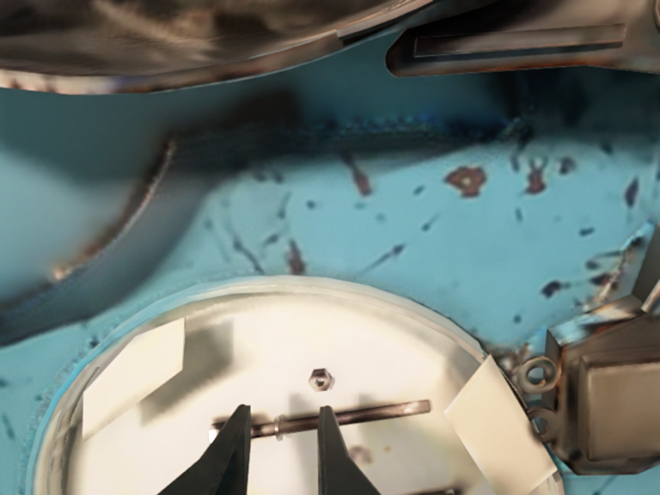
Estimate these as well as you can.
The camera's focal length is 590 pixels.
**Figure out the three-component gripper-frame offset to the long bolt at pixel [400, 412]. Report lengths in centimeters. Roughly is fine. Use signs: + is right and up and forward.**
3, 0, 2

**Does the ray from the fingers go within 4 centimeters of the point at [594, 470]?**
nope

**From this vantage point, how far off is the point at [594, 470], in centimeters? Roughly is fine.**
17

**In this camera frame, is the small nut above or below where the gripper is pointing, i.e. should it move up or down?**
up

